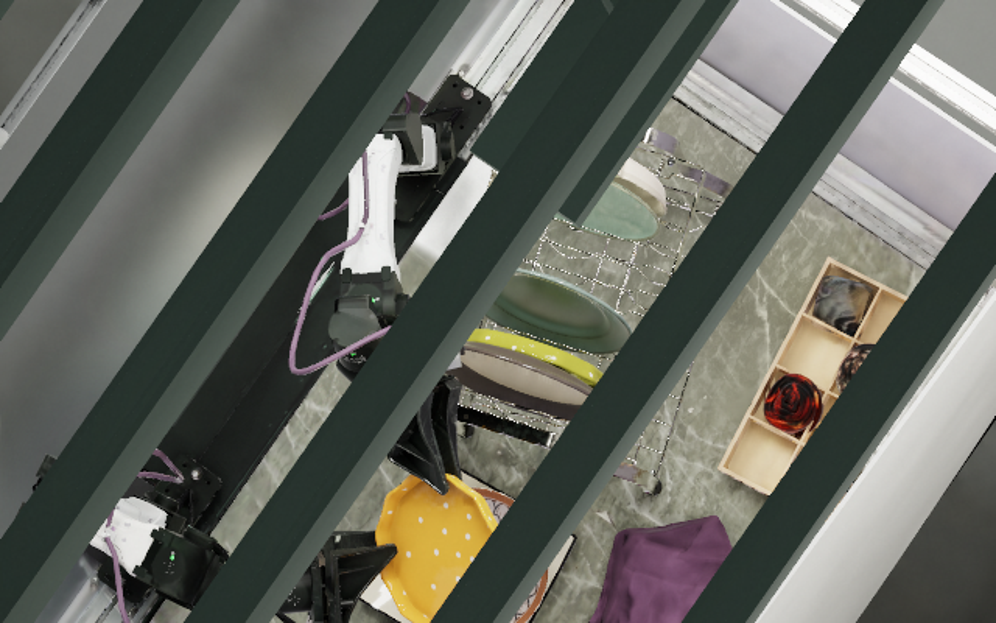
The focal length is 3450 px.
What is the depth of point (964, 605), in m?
5.163
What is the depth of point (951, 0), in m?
5.273
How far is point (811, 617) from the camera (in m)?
4.100
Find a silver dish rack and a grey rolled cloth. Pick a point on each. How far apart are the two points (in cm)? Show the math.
Silver dish rack: at (687, 172), depth ≈ 428.6 cm
Grey rolled cloth: at (845, 316), depth ≈ 441.8 cm
Offset across the image ≈ 27.7 cm
Depth offset = 441.8 − 428.6 = 13.2 cm
Distance = √(offset across the image² + depth offset²) = √(27.7² + 13.2²) = 30.7 cm
